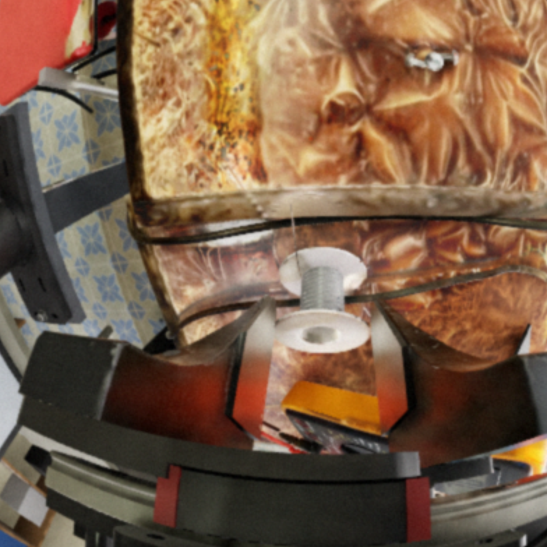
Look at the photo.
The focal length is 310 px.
The white solder spool at <341, 275> is at a depth of seventeen centimetres.
As far as I can tell, pixel <339, 420> is eighteen centimetres from the camera.
The real-world distance between the seat at <66, 34> and the white solder spool at <341, 275> is approximately seventy-two centimetres.
Of pixel <4, 140> and the seat at <66, 34>, the one in front from the camera's view is pixel <4, 140>.
Depth-wise, of pixel <108, 254> and pixel <317, 434>, the nearer is pixel <317, 434>.
